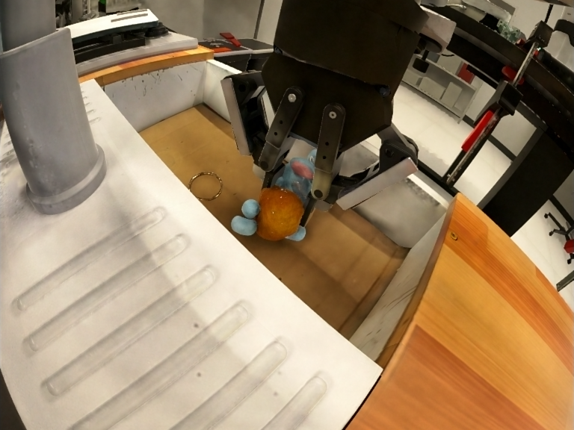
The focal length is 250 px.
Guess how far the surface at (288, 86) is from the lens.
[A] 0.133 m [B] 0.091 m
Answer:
A
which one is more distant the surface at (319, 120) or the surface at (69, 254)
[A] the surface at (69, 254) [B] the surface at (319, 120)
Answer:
B
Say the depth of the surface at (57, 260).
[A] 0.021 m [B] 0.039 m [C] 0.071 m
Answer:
C
